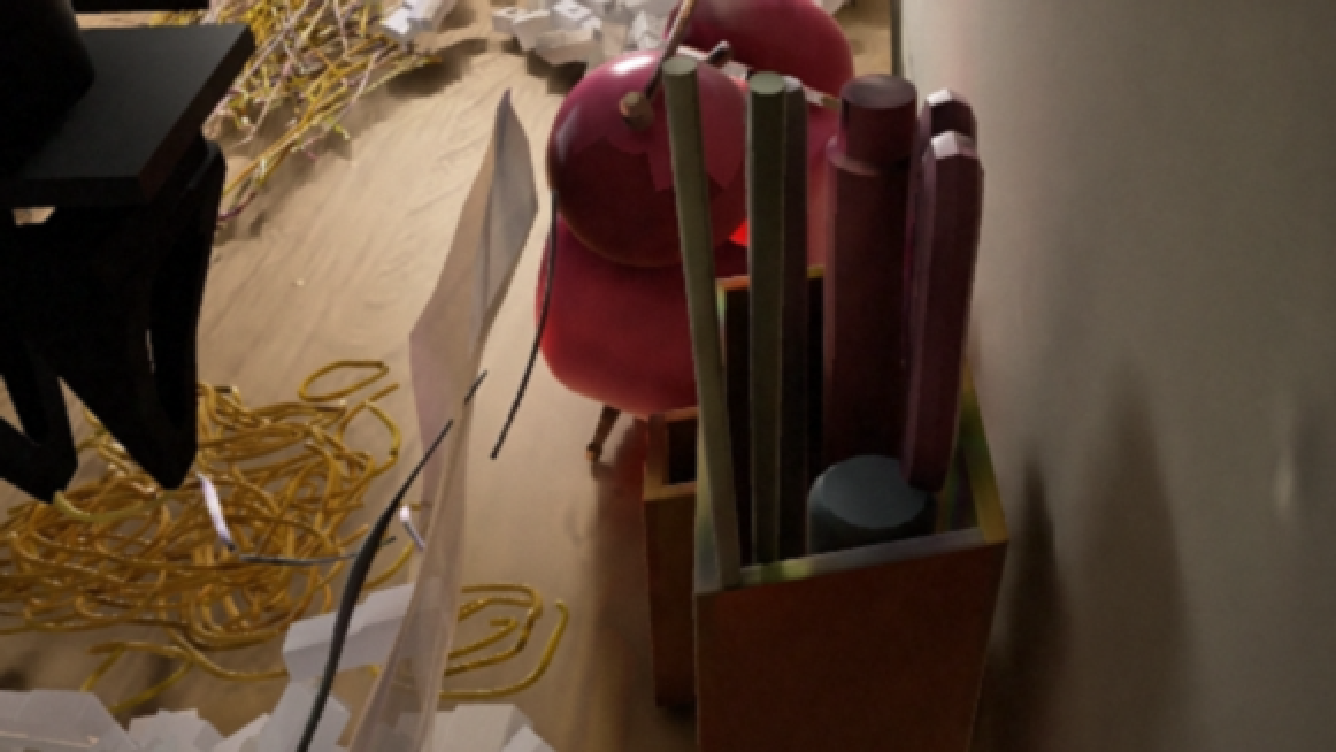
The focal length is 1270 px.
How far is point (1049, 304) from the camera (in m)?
0.182
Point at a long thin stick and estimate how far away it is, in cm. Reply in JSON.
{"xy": [716, 428], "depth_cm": 13.9}
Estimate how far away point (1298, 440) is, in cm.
8.7
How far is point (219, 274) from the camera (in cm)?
42.1
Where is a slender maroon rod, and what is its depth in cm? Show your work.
Pixel: (937, 362)
Edge pixels: (922, 489), (953, 92)
Size in the image = √((953 − 922)² + (489 − 92)²) = 398 px
Real size ≈ 5.2 cm
Depth = focal length × real size / size in the image = 1270 × 5.2 / 398 = 16.6 cm
